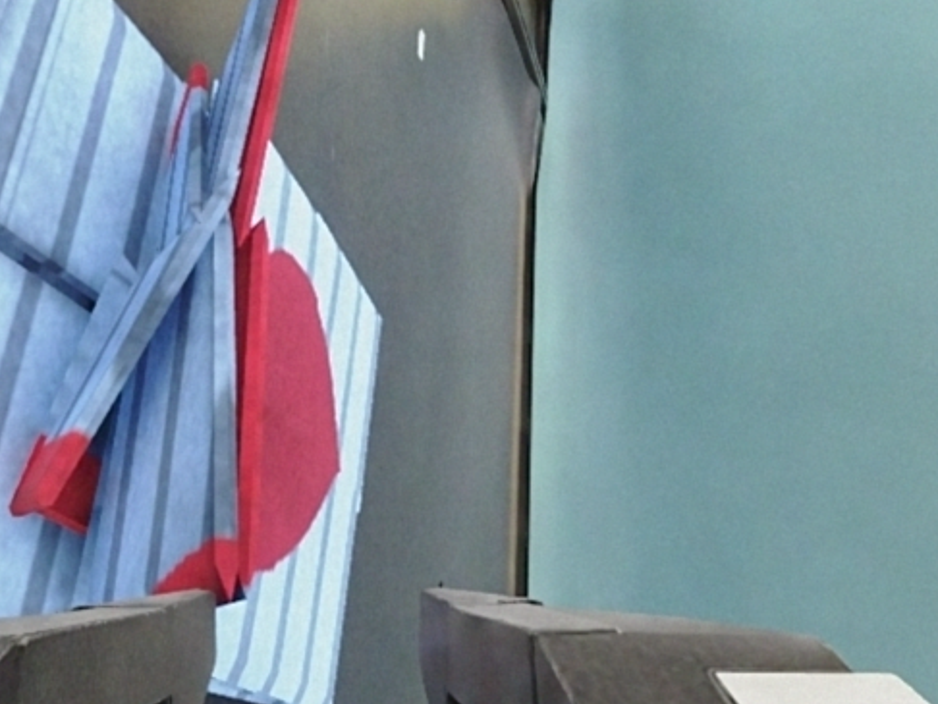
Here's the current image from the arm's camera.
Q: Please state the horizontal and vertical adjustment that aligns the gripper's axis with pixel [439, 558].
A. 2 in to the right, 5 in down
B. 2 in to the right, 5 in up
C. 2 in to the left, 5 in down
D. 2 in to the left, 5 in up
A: A. 2 in to the right, 5 in down
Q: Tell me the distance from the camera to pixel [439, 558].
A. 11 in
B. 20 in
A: B. 20 in
